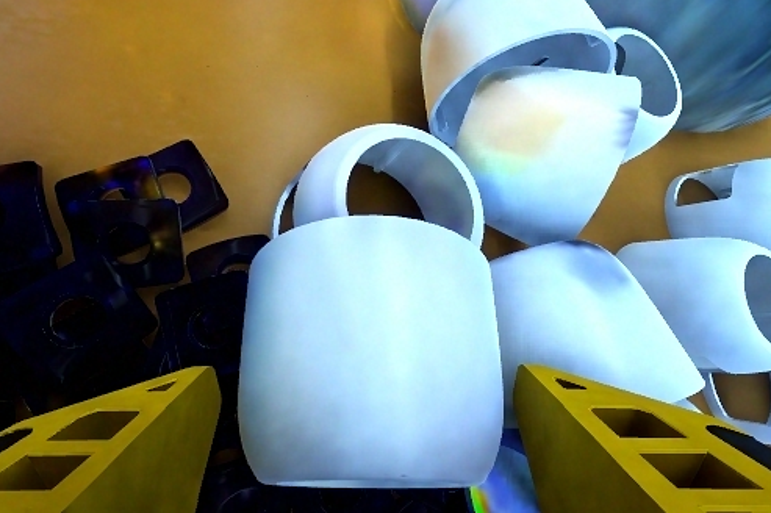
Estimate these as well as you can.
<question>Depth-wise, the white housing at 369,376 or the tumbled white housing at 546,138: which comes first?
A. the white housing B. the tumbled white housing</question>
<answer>A</answer>
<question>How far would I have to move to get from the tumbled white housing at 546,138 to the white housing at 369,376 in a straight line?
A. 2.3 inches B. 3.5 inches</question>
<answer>B</answer>
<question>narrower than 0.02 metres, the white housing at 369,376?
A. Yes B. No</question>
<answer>B</answer>
